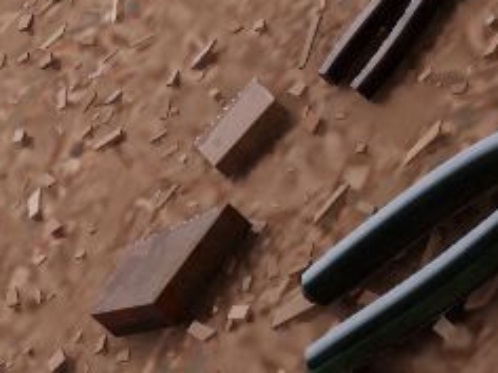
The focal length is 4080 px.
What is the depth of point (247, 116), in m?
1.471
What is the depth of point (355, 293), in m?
1.358
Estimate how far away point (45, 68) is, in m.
1.623
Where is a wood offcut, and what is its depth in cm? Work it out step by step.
Position in the image: (250, 114)
Edges: (210, 162), (272, 93)
Apparent span = √((272 − 210)² + (162 − 93)²) = 93 px
True span ≈ 3.3 cm
Distance from the camera = focal length × true span / apparent span = 4080 × 3.3 / 93 = 144.8 cm
